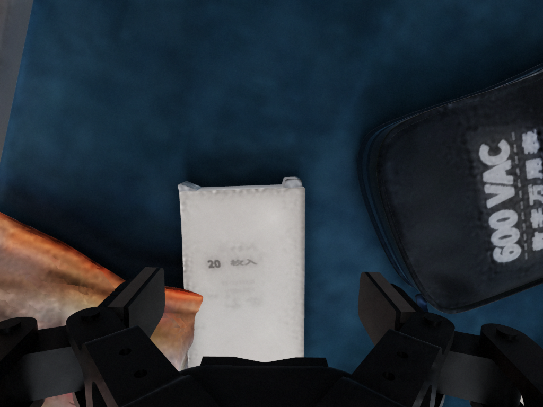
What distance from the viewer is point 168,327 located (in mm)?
191

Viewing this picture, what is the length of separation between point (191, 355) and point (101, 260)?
8.8 centimetres

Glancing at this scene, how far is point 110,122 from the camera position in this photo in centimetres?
20.6

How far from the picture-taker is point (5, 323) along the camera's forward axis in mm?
86

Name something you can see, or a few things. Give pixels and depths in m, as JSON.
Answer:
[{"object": "white box", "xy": [235, 315], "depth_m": 0.206}]

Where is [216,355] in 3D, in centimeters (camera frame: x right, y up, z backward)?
(-3.6, -9.9, -21.0)

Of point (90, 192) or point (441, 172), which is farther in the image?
point (90, 192)

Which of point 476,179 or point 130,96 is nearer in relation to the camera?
point 476,179

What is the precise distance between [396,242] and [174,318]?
0.14 meters

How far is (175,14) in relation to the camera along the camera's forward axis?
19.7 centimetres

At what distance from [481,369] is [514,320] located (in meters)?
0.20

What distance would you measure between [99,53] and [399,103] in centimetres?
19.2

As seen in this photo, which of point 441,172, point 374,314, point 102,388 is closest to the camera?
point 102,388

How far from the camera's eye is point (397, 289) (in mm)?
130

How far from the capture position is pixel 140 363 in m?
0.07

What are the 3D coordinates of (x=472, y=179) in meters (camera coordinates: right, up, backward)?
(0.110, 0.013, -0.178)

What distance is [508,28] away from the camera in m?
0.21

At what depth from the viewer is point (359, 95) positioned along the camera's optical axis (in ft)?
0.69
